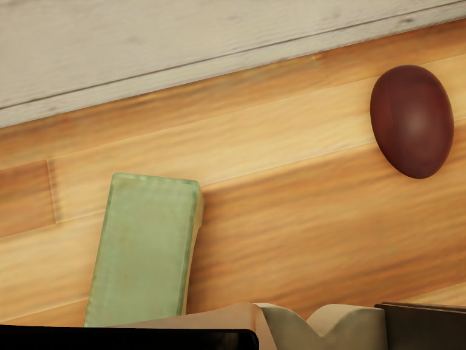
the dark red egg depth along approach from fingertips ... 9 cm
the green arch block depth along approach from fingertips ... 5 cm
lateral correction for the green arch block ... Left
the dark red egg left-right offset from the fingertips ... 6 cm to the right
